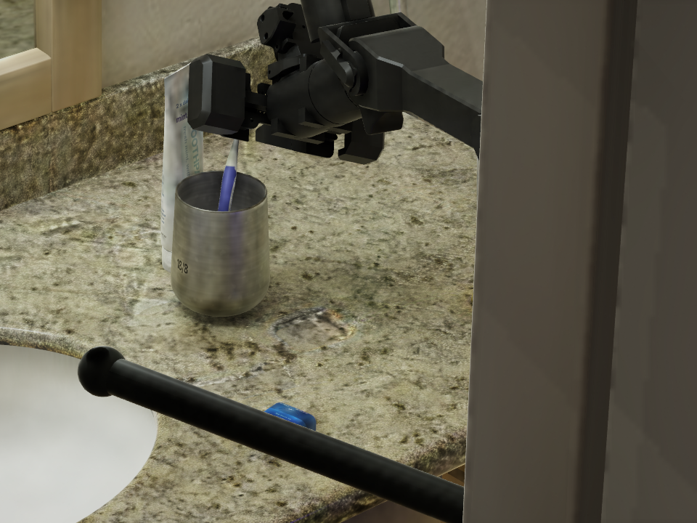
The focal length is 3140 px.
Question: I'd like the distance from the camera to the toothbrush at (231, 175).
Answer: Depth: 2.71 meters.

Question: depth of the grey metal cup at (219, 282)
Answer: The grey metal cup at (219, 282) sits about 2.68 meters away.

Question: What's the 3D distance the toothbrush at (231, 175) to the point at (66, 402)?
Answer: About 0.24 meters.

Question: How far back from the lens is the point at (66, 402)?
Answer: Close to 2.71 meters.

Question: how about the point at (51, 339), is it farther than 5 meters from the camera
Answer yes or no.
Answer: No.

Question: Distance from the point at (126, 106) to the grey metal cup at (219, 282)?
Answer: Straight line: 0.32 meters.

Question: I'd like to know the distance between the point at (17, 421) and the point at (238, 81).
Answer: ~0.37 meters

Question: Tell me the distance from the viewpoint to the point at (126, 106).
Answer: The depth is 2.94 meters.

